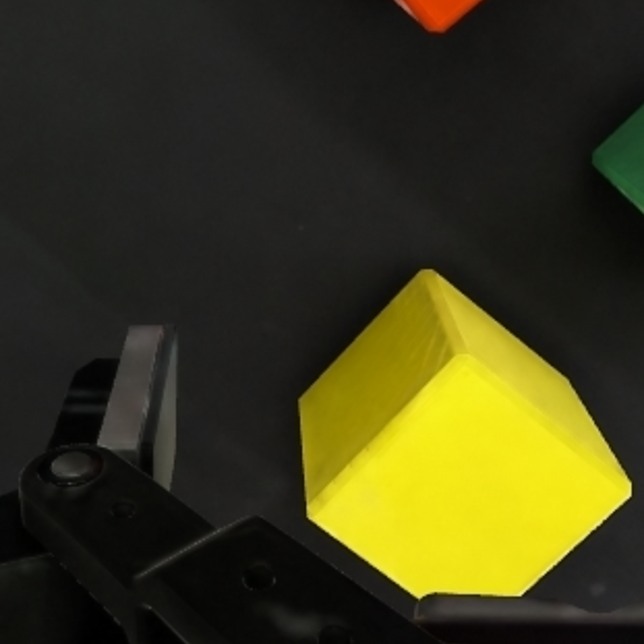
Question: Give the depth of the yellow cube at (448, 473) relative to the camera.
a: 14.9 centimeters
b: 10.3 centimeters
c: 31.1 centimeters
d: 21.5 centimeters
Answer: d

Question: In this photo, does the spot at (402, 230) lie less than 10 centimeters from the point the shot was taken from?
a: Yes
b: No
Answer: b

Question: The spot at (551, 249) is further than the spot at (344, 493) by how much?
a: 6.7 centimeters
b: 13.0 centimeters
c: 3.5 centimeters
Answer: c

